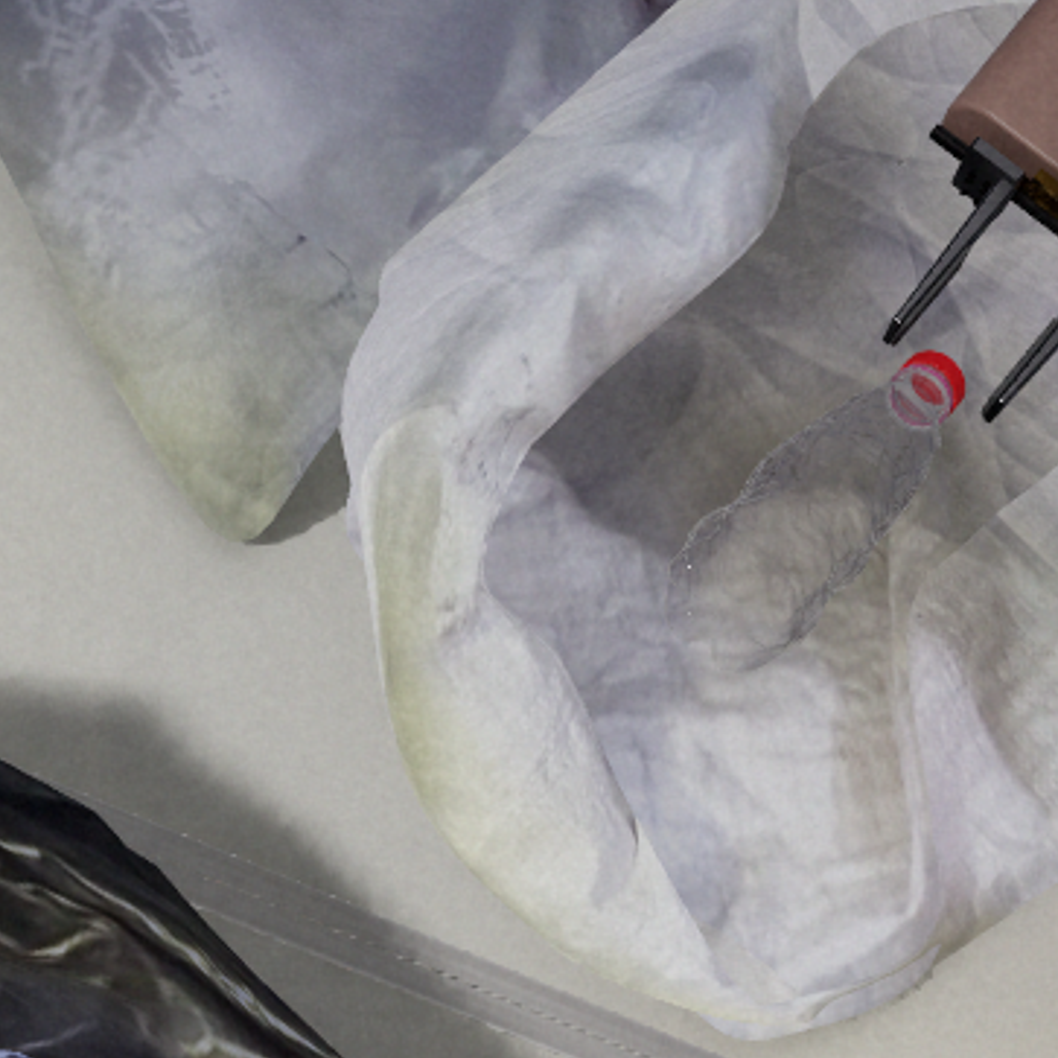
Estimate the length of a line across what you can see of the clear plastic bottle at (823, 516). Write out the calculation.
Real span ≈ 5.8 cm
Edge pixels: (760, 463), (870, 556)
Span in the image = √((870 - 760)² + (556 - 463)²) = 144 px
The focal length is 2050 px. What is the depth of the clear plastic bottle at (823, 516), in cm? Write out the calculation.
Distance = focal length × real span / span in the image = 2050 × 5.8 / 144 = 82.6 cm
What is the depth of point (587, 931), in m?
0.637
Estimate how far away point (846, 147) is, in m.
1.044
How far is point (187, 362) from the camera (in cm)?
74.0
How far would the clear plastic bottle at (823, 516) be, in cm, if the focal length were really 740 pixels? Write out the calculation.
Distance = focal length × real span / span in the image = 740 × 5.8 / 144 = 29.8 cm
